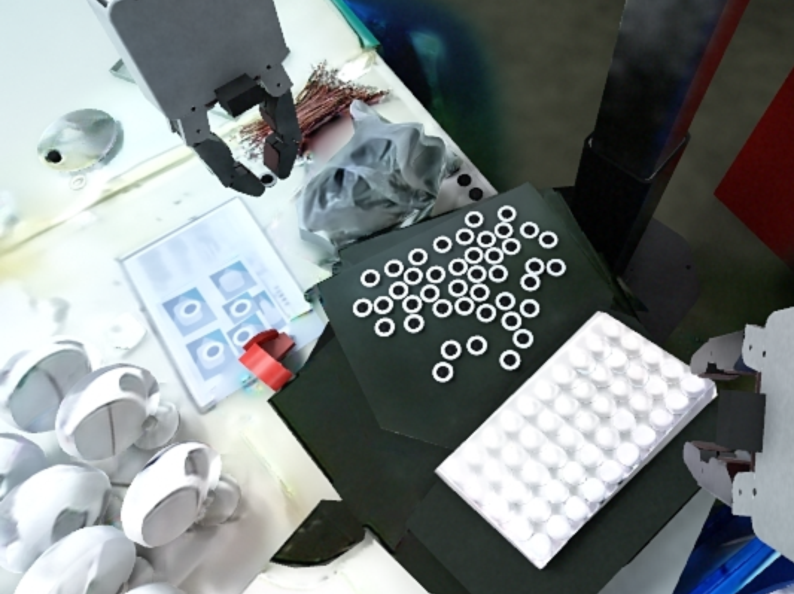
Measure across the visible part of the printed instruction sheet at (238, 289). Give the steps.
Real span ≈ 21.2 cm
Edge pixels: (158, 336), (283, 264)
Span in pixels = √((283 - 158)² + (336 - 264)²) = 144 px
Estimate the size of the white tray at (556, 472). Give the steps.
Real span ≈ 29.5 cm
Edge pixels: (487, 520), (661, 348)
Span in pixels = √((661 - 487)² + (520 - 348)²) = 245 px
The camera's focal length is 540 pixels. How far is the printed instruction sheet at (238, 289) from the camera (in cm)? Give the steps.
Distance from the camera = focal length · real span / span in pixels = 540 · 21.2 / 144 = 79.5 cm
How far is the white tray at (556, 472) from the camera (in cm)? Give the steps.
Distance from the camera = focal length · real span / span in pixels = 540 · 29.5 / 245 = 65.0 cm
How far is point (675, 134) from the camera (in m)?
0.868
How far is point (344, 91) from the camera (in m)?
0.976
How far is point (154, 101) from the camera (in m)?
0.542
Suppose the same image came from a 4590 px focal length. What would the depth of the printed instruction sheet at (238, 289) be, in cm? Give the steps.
Distance from the camera = focal length · real span / span in pixels = 4590 · 21.2 / 144 = 675.8 cm
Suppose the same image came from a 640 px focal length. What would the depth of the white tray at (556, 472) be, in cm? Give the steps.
Distance from the camera = focal length · real span / span in pixels = 640 · 29.5 / 245 = 77.1 cm
